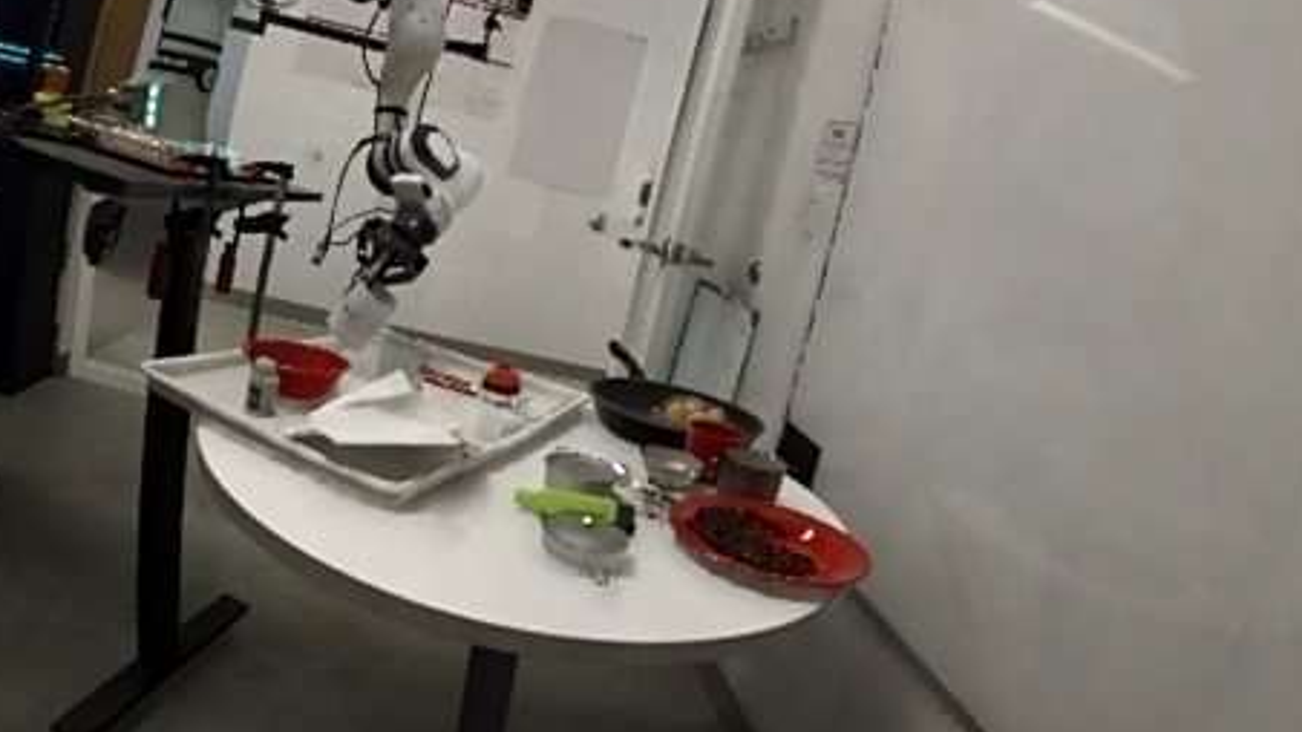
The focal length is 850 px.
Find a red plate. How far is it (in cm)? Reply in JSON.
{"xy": [848, 560], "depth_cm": 101.0}
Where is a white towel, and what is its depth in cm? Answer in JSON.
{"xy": [407, 419], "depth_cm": 96.7}
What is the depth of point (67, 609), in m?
1.339
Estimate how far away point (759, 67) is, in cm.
261.6
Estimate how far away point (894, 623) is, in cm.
122.8
